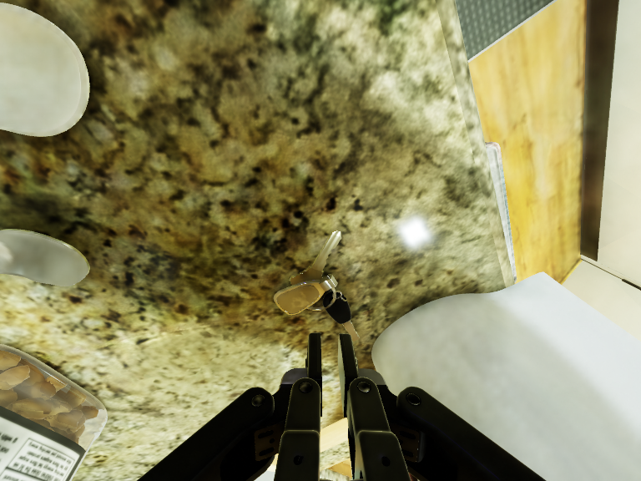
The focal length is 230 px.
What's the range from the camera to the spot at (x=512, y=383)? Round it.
It's 13cm away.

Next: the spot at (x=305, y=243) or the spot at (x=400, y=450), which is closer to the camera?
That's the spot at (x=400, y=450).

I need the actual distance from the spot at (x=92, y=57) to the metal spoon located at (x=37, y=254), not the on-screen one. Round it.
~10cm

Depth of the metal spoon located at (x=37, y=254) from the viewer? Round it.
12cm from the camera.

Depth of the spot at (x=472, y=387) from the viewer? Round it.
The spot at (x=472, y=387) sits about 13cm away.

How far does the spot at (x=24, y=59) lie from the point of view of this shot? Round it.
Its depth is about 8cm.

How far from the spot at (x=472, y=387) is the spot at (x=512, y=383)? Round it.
roughly 2cm

